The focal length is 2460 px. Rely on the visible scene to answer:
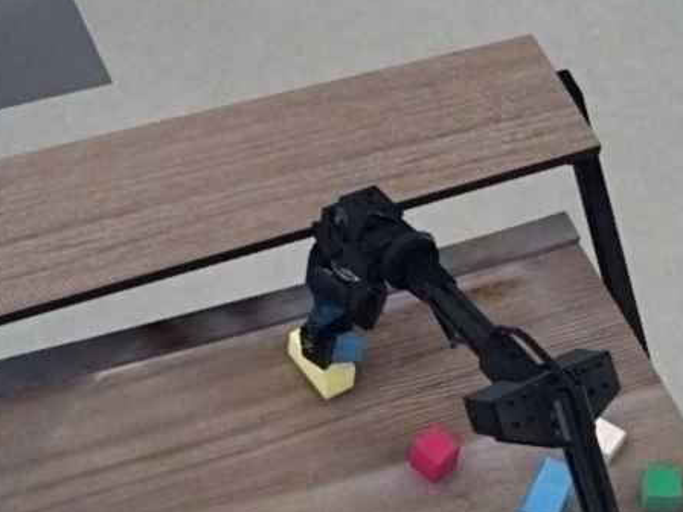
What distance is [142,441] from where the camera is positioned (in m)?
2.077

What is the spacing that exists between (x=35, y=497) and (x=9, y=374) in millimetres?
126

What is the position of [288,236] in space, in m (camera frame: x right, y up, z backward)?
(-0.044, 0.016, -2.068)

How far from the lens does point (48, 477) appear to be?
80.52 inches

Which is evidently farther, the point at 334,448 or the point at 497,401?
the point at 334,448

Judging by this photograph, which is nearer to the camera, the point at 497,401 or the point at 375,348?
the point at 497,401

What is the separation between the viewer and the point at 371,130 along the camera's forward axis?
2150 mm

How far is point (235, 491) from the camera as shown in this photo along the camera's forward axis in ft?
6.733

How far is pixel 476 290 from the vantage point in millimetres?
2215

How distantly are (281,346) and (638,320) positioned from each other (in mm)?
329

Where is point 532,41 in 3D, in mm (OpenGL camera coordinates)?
(174, 195, -2238)

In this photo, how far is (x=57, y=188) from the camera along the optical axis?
2.076m

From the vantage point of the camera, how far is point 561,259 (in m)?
2.247

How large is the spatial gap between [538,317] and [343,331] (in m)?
0.239

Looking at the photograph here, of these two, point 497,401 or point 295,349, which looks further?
point 295,349

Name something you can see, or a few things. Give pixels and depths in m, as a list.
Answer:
- red cube (438,447): 2.062 m
- green cube (657,499): 2.053 m

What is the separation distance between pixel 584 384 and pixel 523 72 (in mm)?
505

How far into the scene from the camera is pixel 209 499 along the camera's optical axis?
6.710ft
